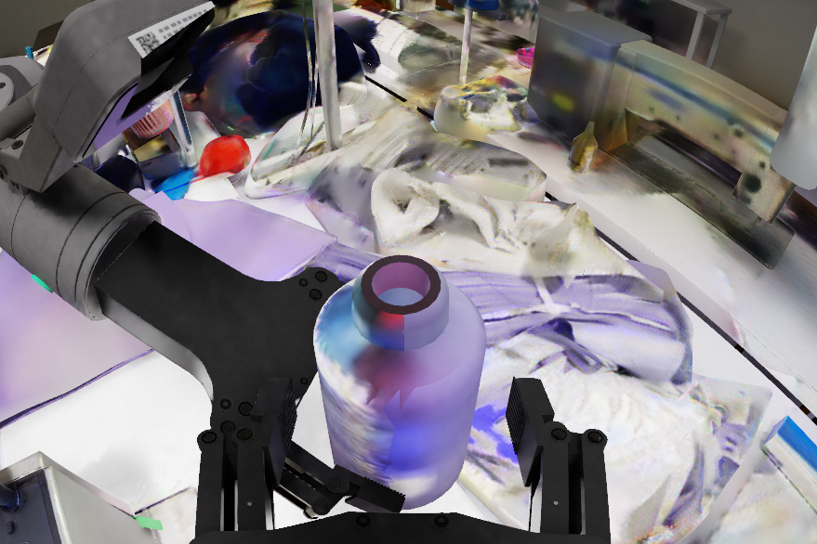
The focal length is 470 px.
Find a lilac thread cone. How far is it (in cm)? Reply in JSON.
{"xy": [395, 314], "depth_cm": 12.1}
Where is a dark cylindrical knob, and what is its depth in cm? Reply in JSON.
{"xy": [4, 494], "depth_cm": 18.0}
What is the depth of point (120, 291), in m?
0.16
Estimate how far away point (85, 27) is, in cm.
7.2
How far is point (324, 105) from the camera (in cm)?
79.8
